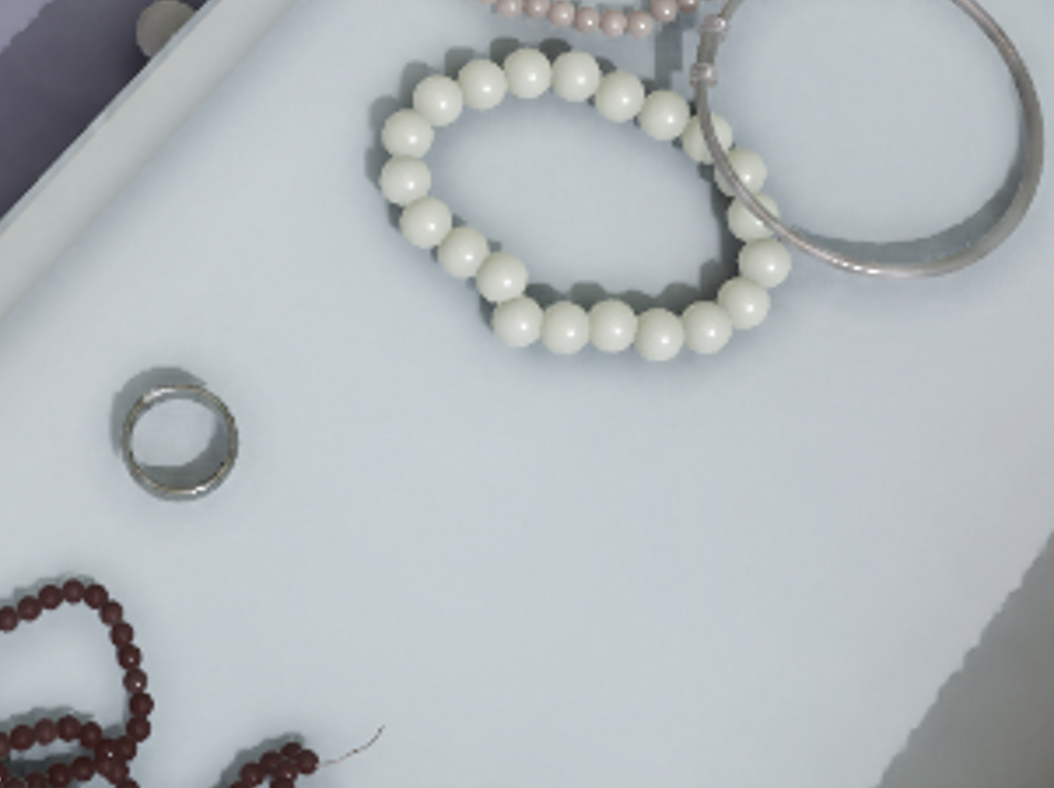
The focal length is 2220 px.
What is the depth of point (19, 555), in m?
0.416
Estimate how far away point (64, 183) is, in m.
0.412
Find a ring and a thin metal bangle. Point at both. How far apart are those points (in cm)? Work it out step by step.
Ring: at (127, 453), depth ≈ 41.6 cm
Thin metal bangle: at (712, 26), depth ≈ 44.6 cm
Difference across the image ≈ 14.1 cm
Depth difference = 44.6 − 41.6 = 3.0 cm
Total distance = √(difference across the image² + depth difference²) = √(14.1² + 3.0²) = 14.4 cm
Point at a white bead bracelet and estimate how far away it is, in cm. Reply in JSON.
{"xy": [663, 327], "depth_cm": 42.6}
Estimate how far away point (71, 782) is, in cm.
40.2
